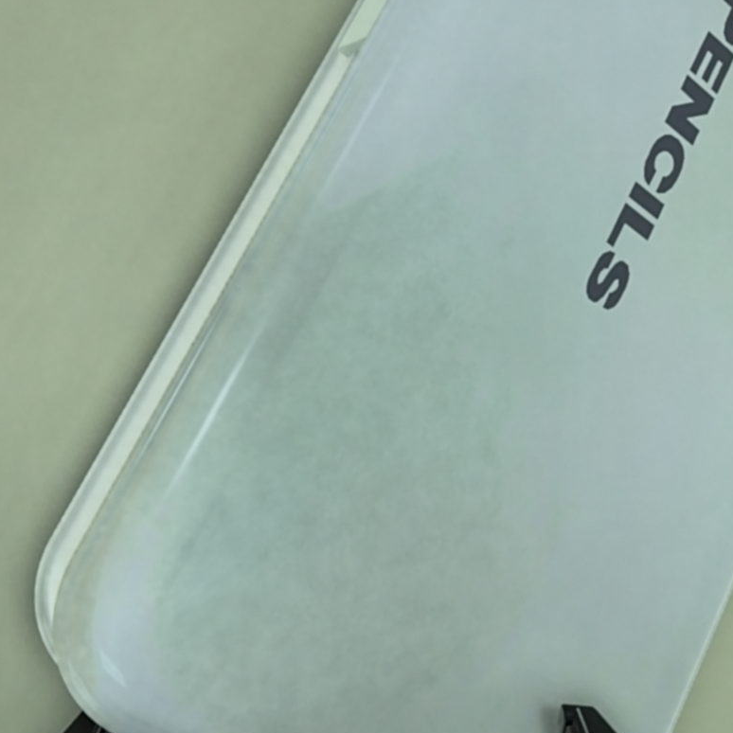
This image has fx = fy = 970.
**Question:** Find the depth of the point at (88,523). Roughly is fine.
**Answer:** Roughly 11 centimeters.

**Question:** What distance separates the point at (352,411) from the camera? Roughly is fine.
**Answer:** Roughly 11 centimeters.

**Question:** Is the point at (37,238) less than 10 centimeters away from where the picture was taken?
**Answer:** No.

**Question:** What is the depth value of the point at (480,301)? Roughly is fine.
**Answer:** Roughly 12 centimeters.

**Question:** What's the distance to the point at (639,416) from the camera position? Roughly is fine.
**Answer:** Roughly 13 centimeters.

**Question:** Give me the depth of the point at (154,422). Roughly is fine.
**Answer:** Roughly 11 centimeters.

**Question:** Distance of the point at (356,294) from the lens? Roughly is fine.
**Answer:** Roughly 11 centimeters.

